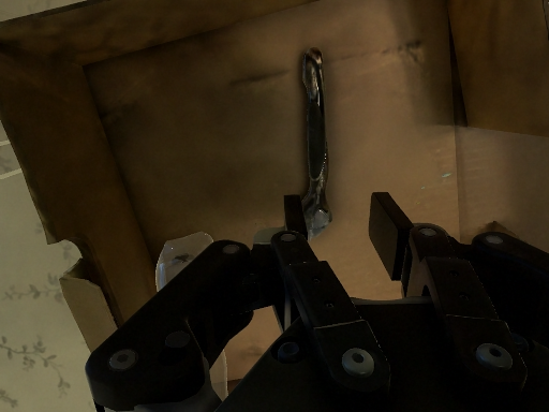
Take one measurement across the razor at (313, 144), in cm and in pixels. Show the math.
Actual size ≈ 12.7 cm
Endpoints: (308, 49), (318, 235)
Size in the image = √((318 − 308)² + (235 − 49)²) = 186 px
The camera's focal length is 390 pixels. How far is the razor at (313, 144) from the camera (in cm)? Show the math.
Distance from the camera = focal length × actual size / size in the image = 390 × 12.7 / 186 = 26.6 cm
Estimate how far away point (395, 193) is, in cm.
28.6
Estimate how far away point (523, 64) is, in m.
0.188
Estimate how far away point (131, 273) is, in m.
0.261
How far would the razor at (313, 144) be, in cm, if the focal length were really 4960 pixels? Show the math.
Distance from the camera = focal length × actual size / size in the image = 4960 × 12.7 / 186 = 338.7 cm
